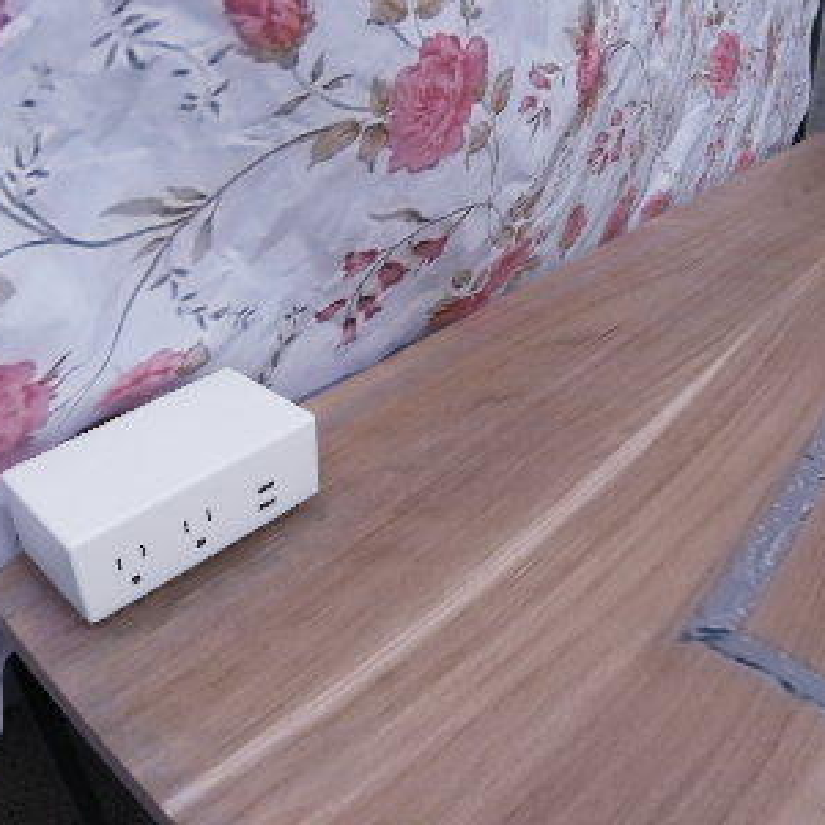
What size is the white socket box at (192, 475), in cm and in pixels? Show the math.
Actual size ≈ 14.8 cm
Endpoints: (30, 556), (311, 416)
Apparent size = sqrt((311 - 30)^2 + (556 - 416)^2) = 314 px
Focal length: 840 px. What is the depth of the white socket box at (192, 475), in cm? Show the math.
Distance from the camera = focal length * actual size / apparent size = 840 * 14.8 / 314 = 39.6 cm
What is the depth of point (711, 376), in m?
0.512
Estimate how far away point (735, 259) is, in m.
0.681
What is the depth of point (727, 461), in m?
0.434
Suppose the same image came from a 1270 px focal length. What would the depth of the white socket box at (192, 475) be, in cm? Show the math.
Distance from the camera = focal length * actual size / apparent size = 1270 * 14.8 / 314 = 59.9 cm
